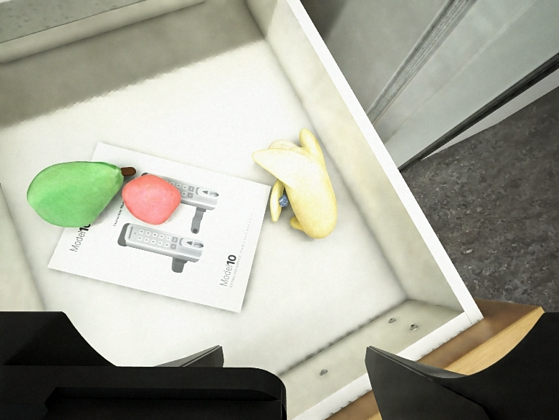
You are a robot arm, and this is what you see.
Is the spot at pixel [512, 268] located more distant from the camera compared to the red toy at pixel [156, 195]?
Yes.
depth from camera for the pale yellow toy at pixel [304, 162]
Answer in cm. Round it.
Roughly 31 centimeters.
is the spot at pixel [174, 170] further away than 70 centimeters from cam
No.
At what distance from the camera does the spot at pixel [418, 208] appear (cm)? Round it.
The camera is 27 centimeters from the spot at pixel [418, 208].
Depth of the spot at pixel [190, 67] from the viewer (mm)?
Roughly 378 millimeters from the viewpoint.
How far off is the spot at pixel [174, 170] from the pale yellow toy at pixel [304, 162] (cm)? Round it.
The distance is about 16 centimeters.
